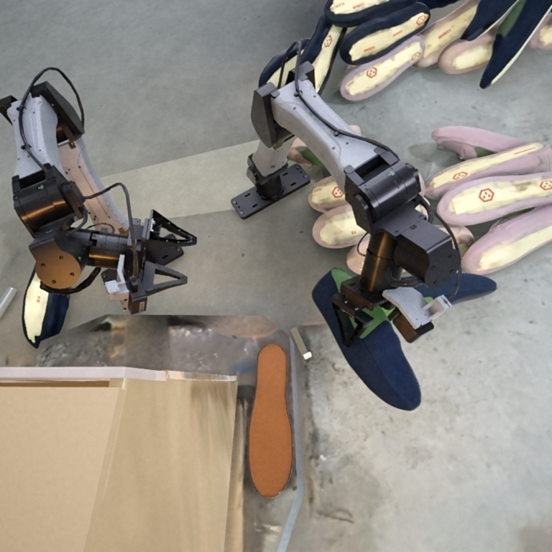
Is it more than 70 cm from the camera to the lilac shoe seen at (x=531, y=192)? Answer yes or no.
yes
Check if the surface at (x=126, y=224) is closer to camera than the surface at (x=116, y=249). Answer yes or no.
no
Figure out whether the surface at (x=101, y=502) or the brown shoe sole seen at (x=262, y=424) is nearer the camera.
the surface at (x=101, y=502)
Depth of the surface at (x=283, y=524) from the viewer?
68.0 cm
how far away is the surface at (x=16, y=507) from the camera in this shot
31.2 cm
Is the surface at (x=402, y=70) nearer than 260 cm to the camera or not? Answer yes or no.
yes
Give the 3D distance separating the brown shoe sole seen at (x=262, y=424) and the lilac shoe seen at (x=531, y=192).
69.9 cm
Give me the range from the camera to the surface at (x=126, y=277).
68.8 cm
